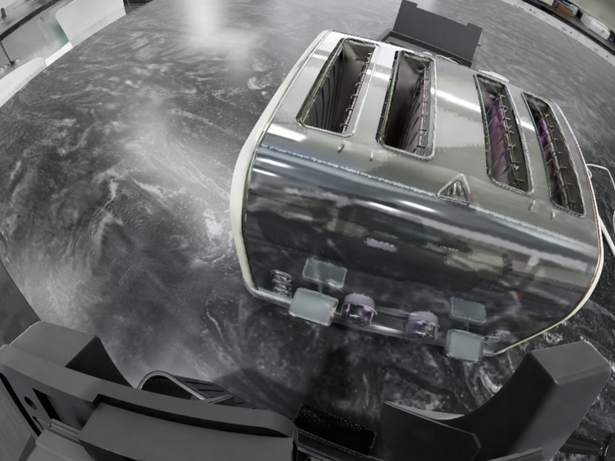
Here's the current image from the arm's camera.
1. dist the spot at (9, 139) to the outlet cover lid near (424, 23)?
94.9 centimeters.
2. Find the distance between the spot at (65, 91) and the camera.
50.3 centimeters.
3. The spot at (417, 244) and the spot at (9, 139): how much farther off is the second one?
26.3 centimeters.
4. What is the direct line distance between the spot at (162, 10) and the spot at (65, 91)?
41.4 centimeters.
